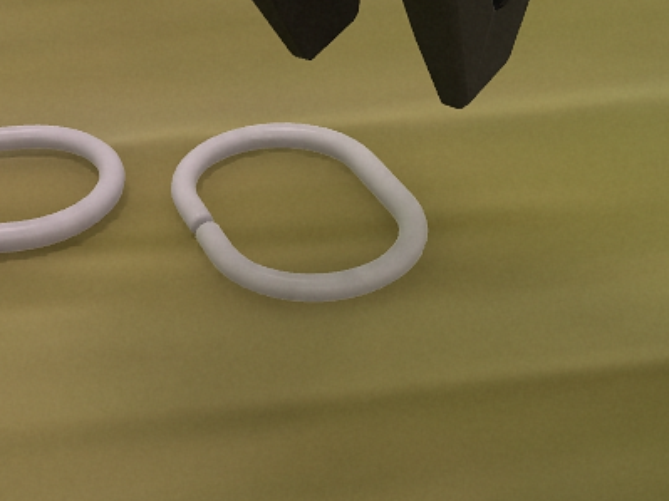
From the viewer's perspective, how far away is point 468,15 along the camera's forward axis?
0.535 feet

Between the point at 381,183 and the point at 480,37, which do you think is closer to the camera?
the point at 480,37

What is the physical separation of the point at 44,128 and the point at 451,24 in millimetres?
110

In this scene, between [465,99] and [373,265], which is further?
[373,265]

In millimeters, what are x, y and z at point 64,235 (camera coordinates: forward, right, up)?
(220, -47, 3)

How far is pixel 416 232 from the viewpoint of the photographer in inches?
8.53

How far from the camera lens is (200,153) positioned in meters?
0.238

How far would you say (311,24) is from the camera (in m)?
0.190

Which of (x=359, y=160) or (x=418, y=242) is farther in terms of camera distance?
(x=359, y=160)

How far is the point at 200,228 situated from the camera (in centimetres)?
21.9

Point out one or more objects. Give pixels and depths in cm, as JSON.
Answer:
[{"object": "white plastic ring", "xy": [259, 133], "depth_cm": 24.5}]

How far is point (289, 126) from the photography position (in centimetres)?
24.6

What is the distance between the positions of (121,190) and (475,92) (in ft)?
0.255

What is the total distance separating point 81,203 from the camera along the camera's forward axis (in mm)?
223

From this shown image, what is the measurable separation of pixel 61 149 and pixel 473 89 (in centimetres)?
9.8

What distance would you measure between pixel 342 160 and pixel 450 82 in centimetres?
6.9

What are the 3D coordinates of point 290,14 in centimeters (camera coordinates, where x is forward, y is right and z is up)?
(18.4, -0.6, 3.4)

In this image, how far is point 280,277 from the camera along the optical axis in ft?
0.678
